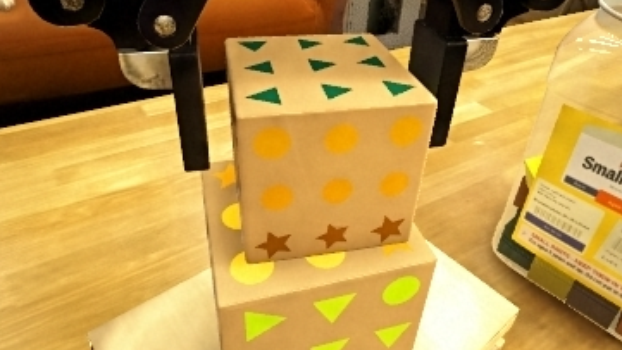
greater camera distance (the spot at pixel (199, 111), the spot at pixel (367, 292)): spot at pixel (367, 292)
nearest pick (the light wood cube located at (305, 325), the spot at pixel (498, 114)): light wood cube located at (305, 325)
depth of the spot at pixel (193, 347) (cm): 19.2
